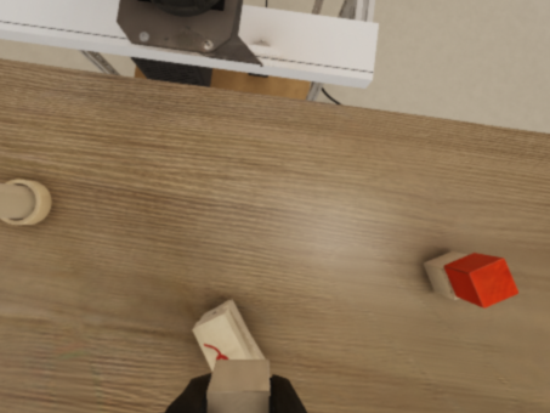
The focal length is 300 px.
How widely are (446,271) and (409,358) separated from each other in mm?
93

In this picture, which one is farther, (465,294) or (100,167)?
(100,167)

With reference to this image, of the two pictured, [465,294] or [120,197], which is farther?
[120,197]

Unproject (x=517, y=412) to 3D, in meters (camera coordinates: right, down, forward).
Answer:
(0.222, 0.189, 0.286)

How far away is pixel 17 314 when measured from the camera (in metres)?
0.264

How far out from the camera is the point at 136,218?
0.894 feet

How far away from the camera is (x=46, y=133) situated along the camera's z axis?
27.1 cm

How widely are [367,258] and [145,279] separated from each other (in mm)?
208

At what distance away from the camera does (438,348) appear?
0.931ft

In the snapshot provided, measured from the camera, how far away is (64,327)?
0.871 feet

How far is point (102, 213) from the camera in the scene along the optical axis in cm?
27.1

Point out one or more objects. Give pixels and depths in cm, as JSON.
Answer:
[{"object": "red cube", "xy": [487, 286], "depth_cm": 22.6}, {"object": "cream block", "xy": [226, 399], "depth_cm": 13.4}]

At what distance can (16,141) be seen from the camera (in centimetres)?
26.9

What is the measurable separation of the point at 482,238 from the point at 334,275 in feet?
0.475

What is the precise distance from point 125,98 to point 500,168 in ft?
1.198

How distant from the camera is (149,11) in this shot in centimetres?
28.7

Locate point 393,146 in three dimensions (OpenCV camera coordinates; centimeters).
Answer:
(11.3, -5.8, 28.8)
